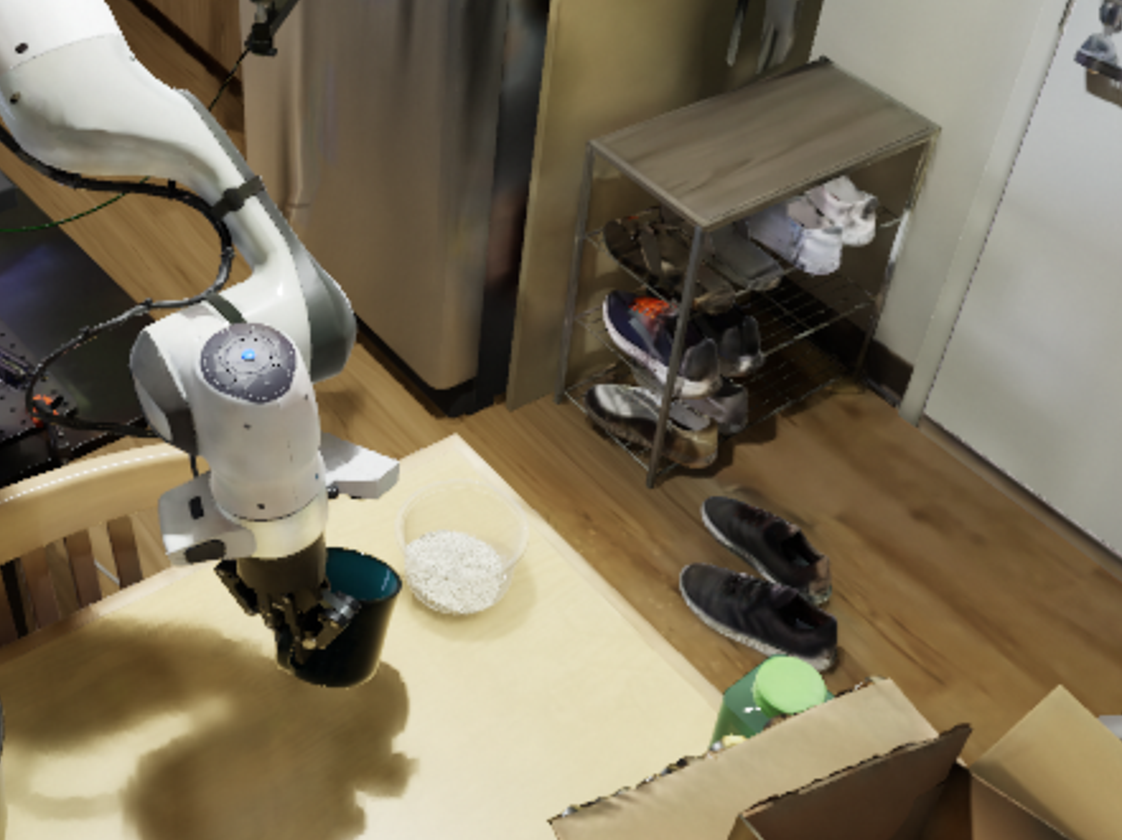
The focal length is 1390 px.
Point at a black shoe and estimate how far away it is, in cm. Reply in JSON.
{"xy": [749, 538], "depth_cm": 253.6}
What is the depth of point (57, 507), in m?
1.396
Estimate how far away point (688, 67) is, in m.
2.568
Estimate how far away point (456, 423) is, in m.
2.787
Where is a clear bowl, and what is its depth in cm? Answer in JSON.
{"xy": [474, 512], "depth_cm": 149.7}
